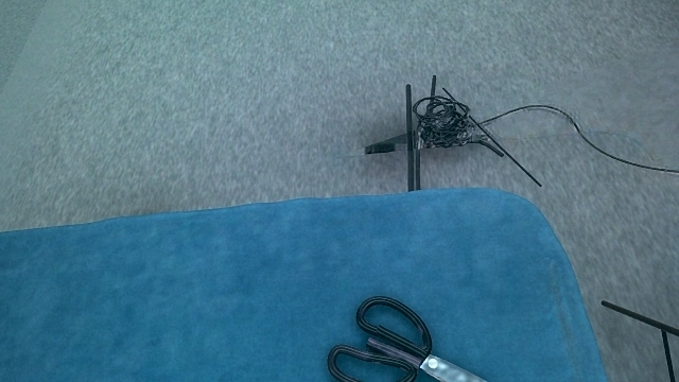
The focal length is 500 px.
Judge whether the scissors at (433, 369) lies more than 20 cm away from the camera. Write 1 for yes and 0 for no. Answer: 1
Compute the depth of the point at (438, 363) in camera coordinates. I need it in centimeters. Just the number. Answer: 35.2
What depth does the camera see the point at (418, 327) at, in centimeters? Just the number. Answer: 36.7
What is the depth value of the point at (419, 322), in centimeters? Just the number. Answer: 36.8
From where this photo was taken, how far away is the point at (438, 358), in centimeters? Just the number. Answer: 35.5
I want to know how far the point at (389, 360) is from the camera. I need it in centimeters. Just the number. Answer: 35.5
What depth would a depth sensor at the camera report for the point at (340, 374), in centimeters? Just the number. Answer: 35.4
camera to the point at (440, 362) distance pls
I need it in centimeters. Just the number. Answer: 35.3
